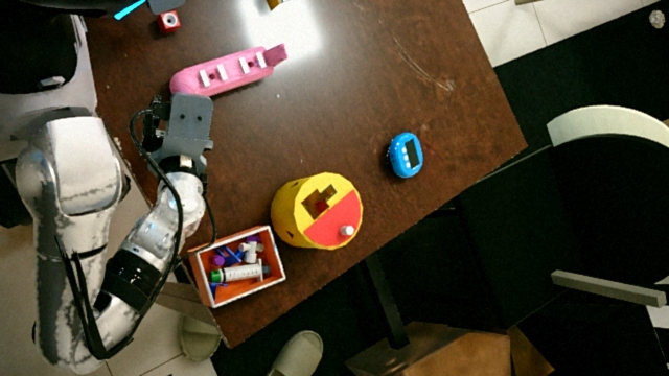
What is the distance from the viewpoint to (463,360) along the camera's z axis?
177.5 cm

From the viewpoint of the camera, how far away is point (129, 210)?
5.460 ft

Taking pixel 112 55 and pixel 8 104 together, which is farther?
pixel 112 55

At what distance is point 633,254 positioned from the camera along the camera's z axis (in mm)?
1666

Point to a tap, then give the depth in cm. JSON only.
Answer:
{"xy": [251, 251], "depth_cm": 100.8}

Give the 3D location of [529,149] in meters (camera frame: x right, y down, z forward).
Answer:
(0.700, -0.137, 2.318)

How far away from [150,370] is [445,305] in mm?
949

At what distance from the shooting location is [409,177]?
115.9 centimetres

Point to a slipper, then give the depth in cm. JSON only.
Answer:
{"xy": [310, 349], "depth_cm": 181.2}

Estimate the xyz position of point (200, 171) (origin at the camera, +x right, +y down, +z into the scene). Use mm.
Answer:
(-175, -21, 842)

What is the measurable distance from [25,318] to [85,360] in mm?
1005

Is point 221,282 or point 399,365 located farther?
point 399,365

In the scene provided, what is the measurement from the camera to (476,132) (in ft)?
4.152

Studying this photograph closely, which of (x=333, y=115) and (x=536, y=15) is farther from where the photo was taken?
(x=536, y=15)

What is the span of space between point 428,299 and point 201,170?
1287 mm

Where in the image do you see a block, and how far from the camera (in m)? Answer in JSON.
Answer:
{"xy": [165, 23], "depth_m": 0.969}

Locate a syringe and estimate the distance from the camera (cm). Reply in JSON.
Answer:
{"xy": [244, 271], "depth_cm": 99.9}

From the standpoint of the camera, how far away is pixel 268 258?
40.71 inches

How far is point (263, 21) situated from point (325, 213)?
0.344m

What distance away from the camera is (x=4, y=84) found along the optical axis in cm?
55.2

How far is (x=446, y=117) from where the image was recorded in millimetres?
1235

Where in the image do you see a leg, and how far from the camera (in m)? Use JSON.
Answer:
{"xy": [209, 73], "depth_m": 0.983}
